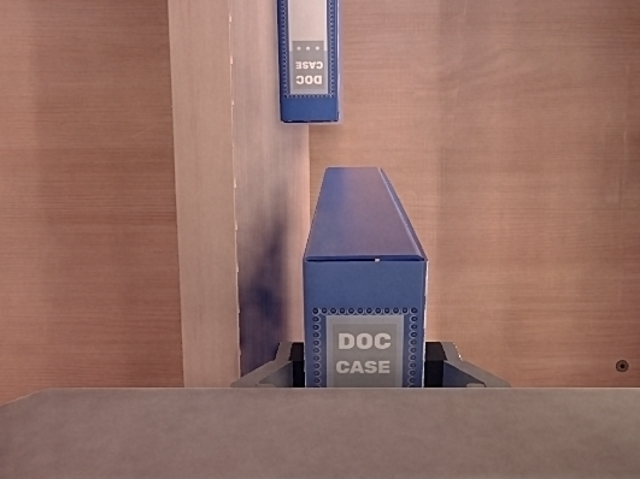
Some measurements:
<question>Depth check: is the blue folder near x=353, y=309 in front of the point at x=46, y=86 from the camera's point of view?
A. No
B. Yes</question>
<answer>B</answer>
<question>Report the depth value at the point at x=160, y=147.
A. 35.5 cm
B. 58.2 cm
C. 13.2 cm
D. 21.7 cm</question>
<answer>B</answer>
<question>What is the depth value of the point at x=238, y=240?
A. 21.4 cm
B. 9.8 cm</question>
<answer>A</answer>
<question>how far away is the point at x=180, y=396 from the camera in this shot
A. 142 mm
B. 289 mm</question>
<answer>A</answer>
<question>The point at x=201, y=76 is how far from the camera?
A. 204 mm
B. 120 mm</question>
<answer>A</answer>
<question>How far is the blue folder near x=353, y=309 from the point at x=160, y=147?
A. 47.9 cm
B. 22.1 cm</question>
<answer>A</answer>
